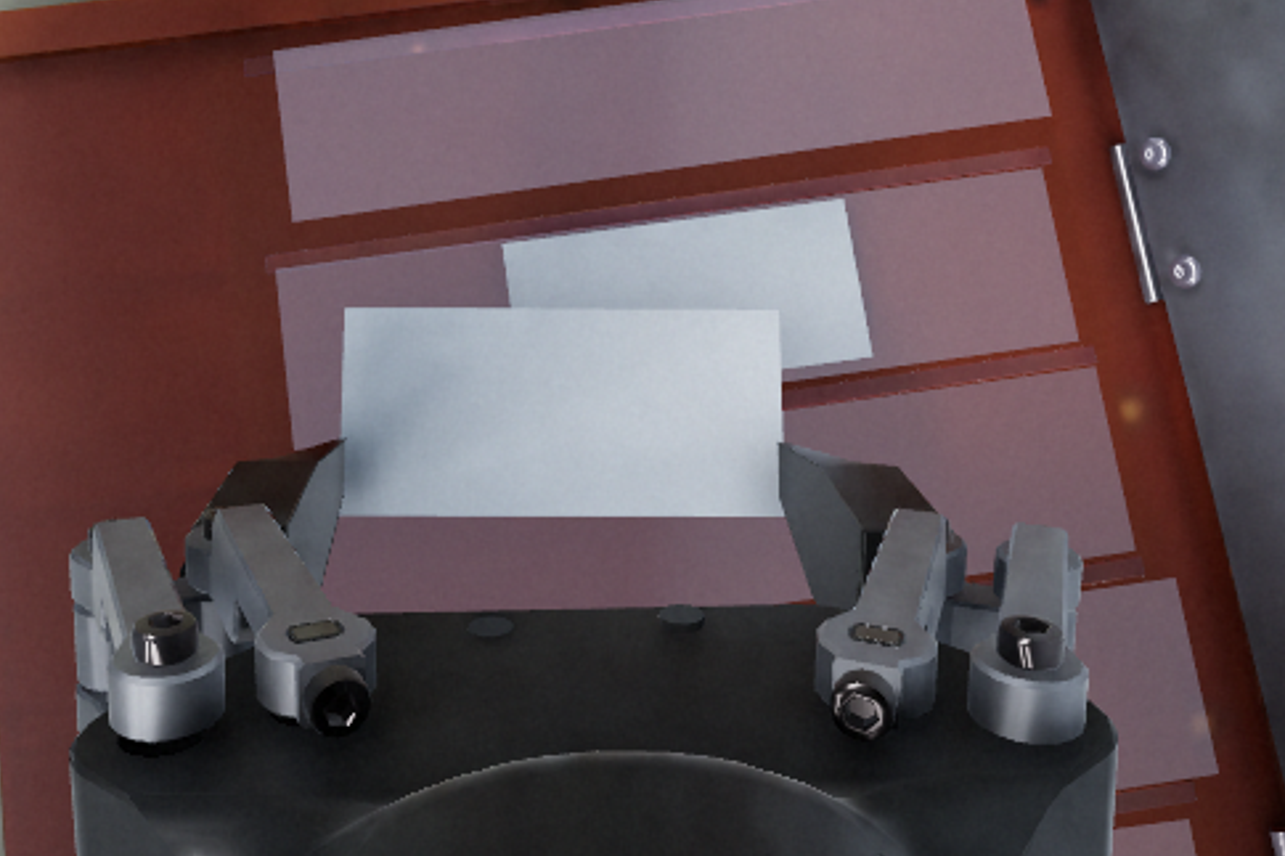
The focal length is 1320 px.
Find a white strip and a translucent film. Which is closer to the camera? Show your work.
White strip: pixel (451, 382), depth ≈ 22.8 cm
Translucent film: pixel (978, 271), depth ≈ 29.0 cm
Depths: 22.8 < 29.0
Closer to the camera: white strip
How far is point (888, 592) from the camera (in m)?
0.132
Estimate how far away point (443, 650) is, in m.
0.132
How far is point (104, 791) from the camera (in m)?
0.109
